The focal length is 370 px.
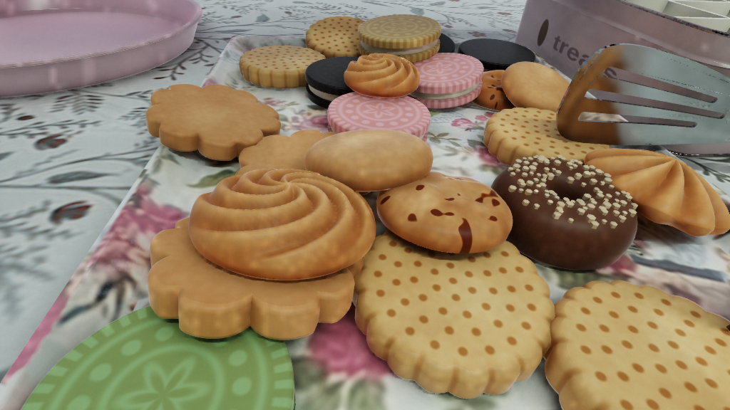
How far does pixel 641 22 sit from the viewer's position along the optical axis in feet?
0.609

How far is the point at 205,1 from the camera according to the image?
0.377 meters

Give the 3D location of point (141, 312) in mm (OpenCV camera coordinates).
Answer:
(-48, 23, 80)

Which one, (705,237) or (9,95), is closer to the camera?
(705,237)

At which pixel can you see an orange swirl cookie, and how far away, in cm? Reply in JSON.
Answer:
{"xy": [237, 223], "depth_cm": 8.1}

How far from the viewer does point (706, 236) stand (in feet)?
0.423

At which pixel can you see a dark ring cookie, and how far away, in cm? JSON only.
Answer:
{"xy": [602, 218], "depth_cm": 10.7}

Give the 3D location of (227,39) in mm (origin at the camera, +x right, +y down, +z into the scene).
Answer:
(-106, -128, 285)

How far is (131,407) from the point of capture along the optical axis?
0.211ft

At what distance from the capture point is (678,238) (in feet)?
0.418

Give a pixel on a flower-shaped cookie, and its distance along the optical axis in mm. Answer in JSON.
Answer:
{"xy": [192, 107], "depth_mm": 151}

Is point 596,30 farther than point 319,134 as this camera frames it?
Yes

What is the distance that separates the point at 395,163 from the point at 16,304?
0.359ft

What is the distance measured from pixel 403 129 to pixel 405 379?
0.321ft

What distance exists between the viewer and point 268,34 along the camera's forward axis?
300 millimetres

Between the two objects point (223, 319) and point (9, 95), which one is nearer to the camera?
point (223, 319)

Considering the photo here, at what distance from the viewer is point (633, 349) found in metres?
0.081

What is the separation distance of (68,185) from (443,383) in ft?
0.486

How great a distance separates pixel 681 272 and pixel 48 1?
450 millimetres

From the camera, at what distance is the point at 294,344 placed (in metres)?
0.090
